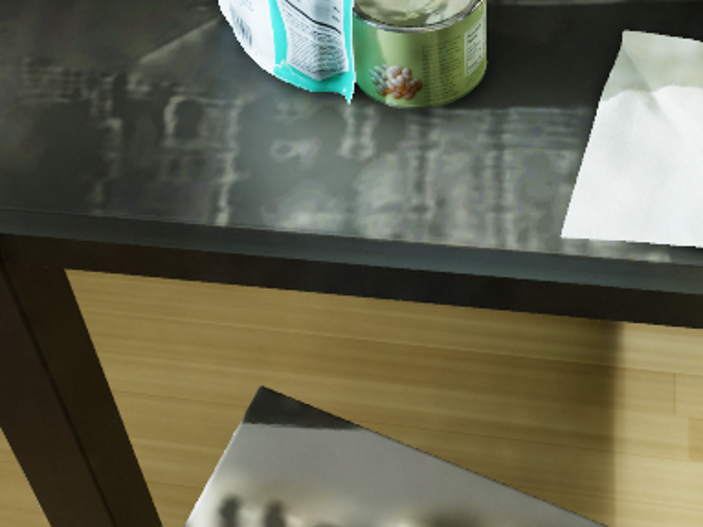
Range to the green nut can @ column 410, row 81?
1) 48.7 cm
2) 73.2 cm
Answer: 2
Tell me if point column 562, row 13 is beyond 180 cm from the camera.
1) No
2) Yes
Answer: 1
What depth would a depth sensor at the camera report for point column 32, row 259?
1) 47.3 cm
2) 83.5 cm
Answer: 2
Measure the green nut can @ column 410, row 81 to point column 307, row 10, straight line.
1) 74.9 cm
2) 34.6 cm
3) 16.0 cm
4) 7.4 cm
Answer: 4
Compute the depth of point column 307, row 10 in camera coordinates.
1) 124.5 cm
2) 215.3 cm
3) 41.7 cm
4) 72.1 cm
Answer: 4
